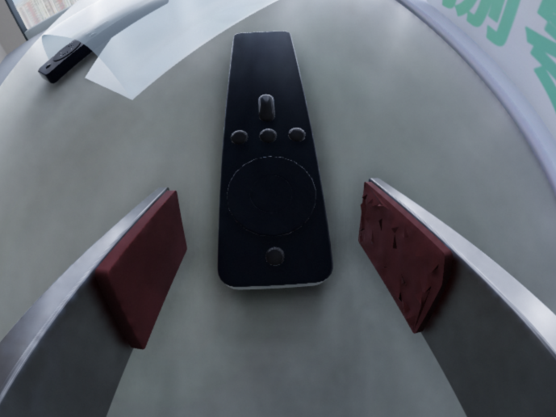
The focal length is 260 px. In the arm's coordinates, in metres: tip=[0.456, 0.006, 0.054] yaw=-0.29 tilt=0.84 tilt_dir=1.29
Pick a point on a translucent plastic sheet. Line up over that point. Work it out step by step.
Translucent plastic sheet: at (154, 14)
Where the gripper would land: (271, 222)
Offset right in the picture ≈ -0.071 m
Offset up in the picture ≈ 0.141 m
Picture right, in the arm's axes = (cos(yaw), sin(yaw)) = (cos(-0.29), sin(-0.29)) = (0.958, -0.286)
Picture up, in the arm's axes = (-sin(yaw), cos(yaw)) = (0.286, 0.958)
Move = offset right × picture right + offset up × picture up = -0.071 × (0.958, -0.286) + 0.141 × (0.286, 0.958) = (-0.028, 0.155) m
New position = tip + move = (0.456, 0.006) + (-0.028, 0.155) = (0.428, 0.161) m
Distance to move = √((-0.028)² + 0.155²) = 0.158 m
Lined up already (within 0.02 m)? 0.158 ≥ 0.02, so no
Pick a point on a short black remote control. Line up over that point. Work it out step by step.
Short black remote control: at (60, 60)
Where the gripper would land: (271, 222)
Offset right in the picture ≈ -0.172 m
Offset up in the picture ≈ 0.148 m
Picture right, in the arm's axes = (cos(yaw), sin(yaw)) = (cos(-0.29), sin(-0.29)) = (0.958, -0.286)
Picture up, in the arm's axes = (-sin(yaw), cos(yaw)) = (0.286, 0.958)
Move = offset right × picture right + offset up × picture up = -0.172 × (0.958, -0.286) + 0.148 × (0.286, 0.958) = (-0.122, 0.191) m
New position = tip + move = (0.456, 0.006) + (-0.122, 0.191) = (0.334, 0.197) m
Distance to move = √((-0.122)² + 0.191²) = 0.227 m
Lined up already (within 0.02 m)? 0.227 ≥ 0.02, so no
